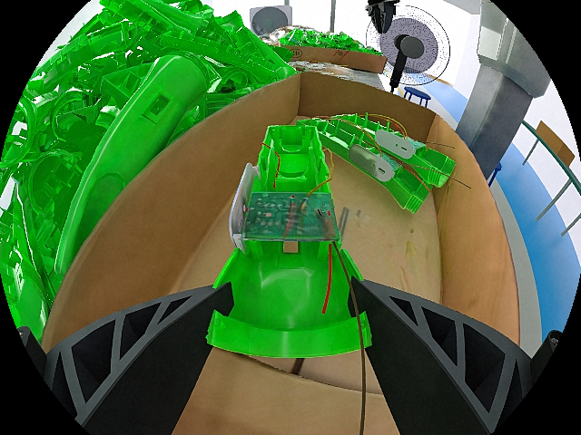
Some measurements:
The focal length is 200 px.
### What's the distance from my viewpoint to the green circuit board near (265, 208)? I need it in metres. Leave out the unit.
0.083

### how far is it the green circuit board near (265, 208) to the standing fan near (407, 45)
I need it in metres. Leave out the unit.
1.116

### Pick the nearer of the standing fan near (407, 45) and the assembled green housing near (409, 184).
assembled green housing

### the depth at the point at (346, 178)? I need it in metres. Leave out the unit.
0.209

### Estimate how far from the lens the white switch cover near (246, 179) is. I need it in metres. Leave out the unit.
0.092

